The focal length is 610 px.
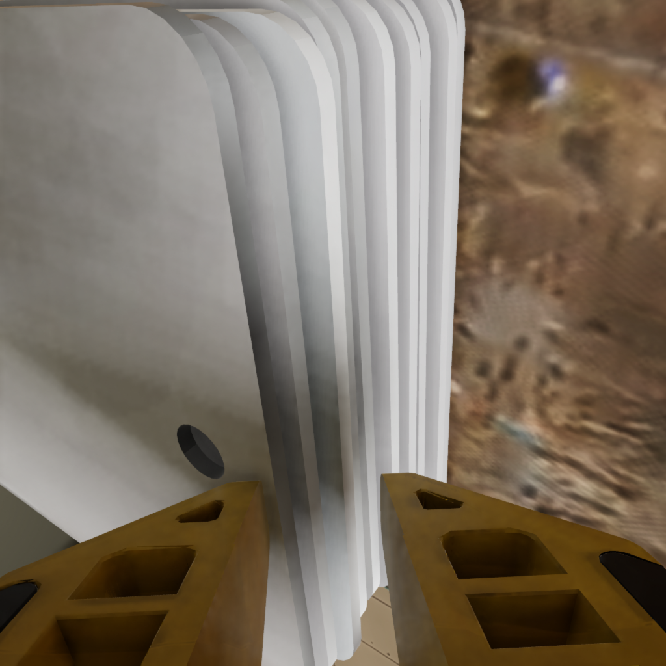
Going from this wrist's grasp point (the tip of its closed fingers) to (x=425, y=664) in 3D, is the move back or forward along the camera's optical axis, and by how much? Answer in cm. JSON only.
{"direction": "back", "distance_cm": 3.4}

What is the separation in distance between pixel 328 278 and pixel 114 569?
44 mm

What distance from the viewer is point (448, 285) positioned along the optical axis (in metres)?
0.122

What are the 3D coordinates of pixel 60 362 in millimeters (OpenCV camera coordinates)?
(-52, 6, 117)

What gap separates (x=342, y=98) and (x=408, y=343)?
48mm

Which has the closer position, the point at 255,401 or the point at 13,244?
the point at 255,401

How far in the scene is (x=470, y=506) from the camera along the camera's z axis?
0.258ft

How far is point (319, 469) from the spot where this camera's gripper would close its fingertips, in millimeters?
9

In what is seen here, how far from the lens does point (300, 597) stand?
4.25 inches

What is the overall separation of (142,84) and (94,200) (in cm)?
2.2

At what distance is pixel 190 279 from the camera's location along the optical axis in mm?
79

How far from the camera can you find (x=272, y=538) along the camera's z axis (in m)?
0.100

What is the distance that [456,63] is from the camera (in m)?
0.105

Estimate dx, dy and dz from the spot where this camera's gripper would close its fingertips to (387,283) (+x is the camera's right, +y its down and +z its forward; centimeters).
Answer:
(1.1, -3.5, 0.5)

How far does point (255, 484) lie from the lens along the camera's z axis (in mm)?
89

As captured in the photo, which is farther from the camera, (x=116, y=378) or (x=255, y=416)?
(x=116, y=378)

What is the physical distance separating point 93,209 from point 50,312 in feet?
0.106

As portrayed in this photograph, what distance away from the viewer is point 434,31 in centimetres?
9.8

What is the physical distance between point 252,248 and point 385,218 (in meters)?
0.030

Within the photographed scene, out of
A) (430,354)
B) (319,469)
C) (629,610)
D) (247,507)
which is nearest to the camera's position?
(629,610)

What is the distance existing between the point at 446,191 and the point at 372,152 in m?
0.023

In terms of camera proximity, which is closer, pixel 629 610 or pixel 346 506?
pixel 629 610

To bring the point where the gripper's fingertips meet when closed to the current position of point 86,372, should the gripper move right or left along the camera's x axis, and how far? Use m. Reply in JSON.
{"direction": "left", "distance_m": 0.044}

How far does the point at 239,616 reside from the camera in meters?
0.074

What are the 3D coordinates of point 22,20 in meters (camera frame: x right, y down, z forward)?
(-0.038, -0.038, 0.075)

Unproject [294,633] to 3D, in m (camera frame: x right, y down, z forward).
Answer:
(-0.007, 0.055, 0.112)

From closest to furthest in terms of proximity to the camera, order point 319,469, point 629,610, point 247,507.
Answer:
point 629,610
point 247,507
point 319,469
